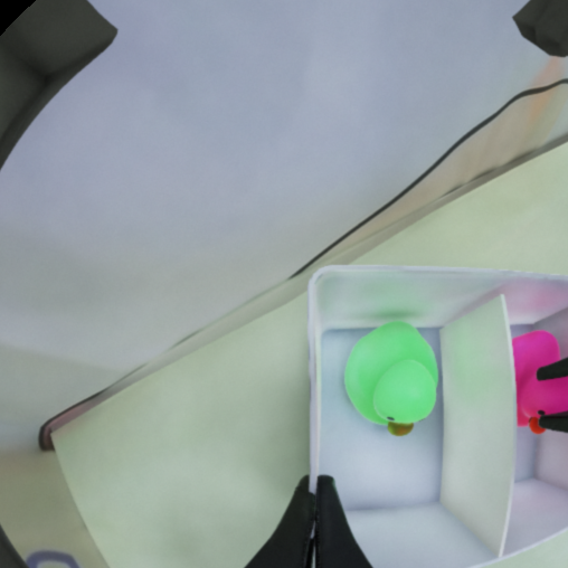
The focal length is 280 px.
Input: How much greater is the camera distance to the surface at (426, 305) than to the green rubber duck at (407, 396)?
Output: ~0.9 in
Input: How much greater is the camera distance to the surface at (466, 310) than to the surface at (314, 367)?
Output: ~1.5 in
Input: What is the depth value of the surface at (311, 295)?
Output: ~3.3 in
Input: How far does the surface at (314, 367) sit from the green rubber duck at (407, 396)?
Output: ~1.7 in
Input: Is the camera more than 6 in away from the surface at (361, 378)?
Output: no
